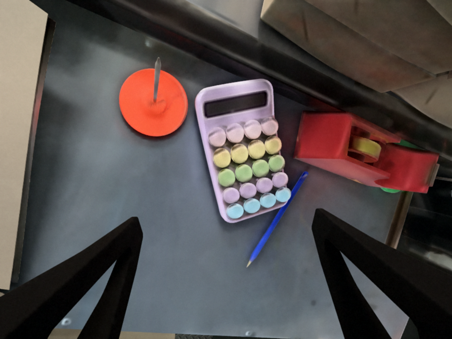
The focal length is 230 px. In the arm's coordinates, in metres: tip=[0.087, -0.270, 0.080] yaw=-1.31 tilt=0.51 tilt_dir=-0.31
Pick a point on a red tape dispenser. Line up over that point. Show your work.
Red tape dispenser: at (404, 167)
Going straight down, the gripper lands at: (188, 178)
Gap right in the picture ≈ 0.247 m
Gap up in the picture ≈ 0.003 m
Picture right, in the arm's axes = (cos(yaw), sin(yaw)) = (cos(-1.31), sin(-1.31)) = (0.258, -0.966)
Picture up, in the arm's axes = (-sin(yaw), cos(yaw)) = (0.966, 0.258)
Move = gap right × picture right + gap up × picture up = 0.247 × (0.258, -0.966) + 0.003 × (0.966, 0.258) = (0.067, -0.238) m
New position = tip + move = (0.087, -0.270) + (0.067, -0.238) = (0.154, -0.508) m
Distance to move = √(0.067² + (-0.238)²) = 0.247 m
Lined up to begin with (within 0.02 m)? 0.247 ≥ 0.02, so no
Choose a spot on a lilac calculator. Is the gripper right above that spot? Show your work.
Lilac calculator: at (253, 161)
Going straight down, the gripper lands at: (188, 178)
Gap right in the picture ≈ 0.071 m
Gap up in the picture ≈ 0.016 m
Picture right, in the arm's axes = (cos(yaw), sin(yaw)) = (cos(-1.31), sin(-1.31)) = (0.258, -0.966)
Picture up, in the arm's axes = (-sin(yaw), cos(yaw)) = (0.966, 0.258)
Move = gap right × picture right + gap up × picture up = 0.071 × (0.258, -0.966) + 0.016 × (0.966, 0.258) = (0.034, -0.064) m
New position = tip + move = (0.087, -0.270) + (0.034, -0.064) = (0.121, -0.334) m
Distance to move = √(0.034² + (-0.064)²) = 0.072 m
Lined up (within 0.02 m)? 0.072 ≥ 0.02, so no
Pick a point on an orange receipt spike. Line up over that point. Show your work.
Orange receipt spike: at (163, 112)
Going straight down, the gripper lands at: (188, 178)
Gap right in the picture ≈ -0.023 m
Gap up in the picture ≈ 0.070 m
Picture right, in the arm's axes = (cos(yaw), sin(yaw)) = (cos(-1.31), sin(-1.31)) = (0.258, -0.966)
Picture up, in the arm's axes = (-sin(yaw), cos(yaw)) = (0.966, 0.258)
Move = gap right × picture right + gap up × picture up = -0.023 × (0.258, -0.966) + 0.070 × (0.966, 0.258) = (0.062, 0.040) m
New position = tip + move = (0.087, -0.270) + (0.062, 0.040) = (0.149, -0.230) m
Distance to move = √(0.062² + 0.040²) = 0.074 m
Lined up to begin with (within 0.02 m)? 0.074 ≥ 0.02, so no
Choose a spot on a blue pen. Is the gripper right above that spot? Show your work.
Blue pen: at (299, 183)
Going straight down, the gripper lands at: (188, 178)
Gap right in the picture ≈ 0.138 m
Gap up in the picture ≈ -0.016 m
Picture right, in the arm's axes = (cos(yaw), sin(yaw)) = (cos(-1.31), sin(-1.31)) = (0.258, -0.966)
Picture up, in the arm's axes = (-sin(yaw), cos(yaw)) = (0.966, 0.258)
Move = gap right × picture right + gap up × picture up = 0.138 × (0.258, -0.966) + (-0.016) × (0.966, 0.258) = (0.020, -0.137) m
New position = tip + move = (0.087, -0.270) + (0.020, -0.137) = (0.107, -0.407) m
Distance to move = √(0.020² + (-0.137)²) = 0.138 m
Lined up (within 0.02 m)? 0.138 ≥ 0.02, so no
